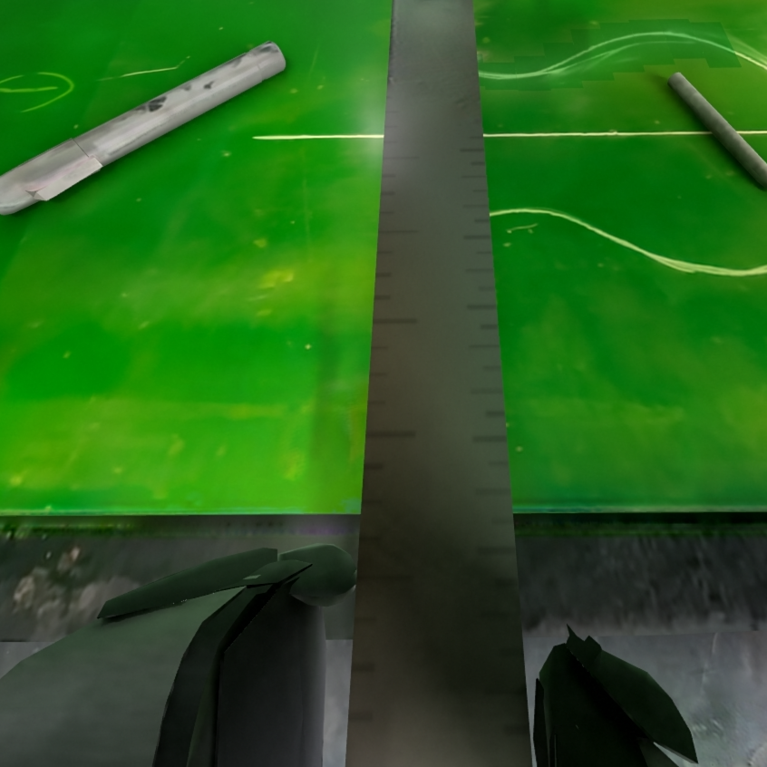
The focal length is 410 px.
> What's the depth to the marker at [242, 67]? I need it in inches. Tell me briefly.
It's roughly 7.2 in from the lens.
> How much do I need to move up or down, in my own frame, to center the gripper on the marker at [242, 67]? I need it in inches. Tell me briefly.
It's 7.7 in up.
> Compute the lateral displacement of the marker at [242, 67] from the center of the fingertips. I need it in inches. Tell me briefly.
Approximately 3.4 in left.
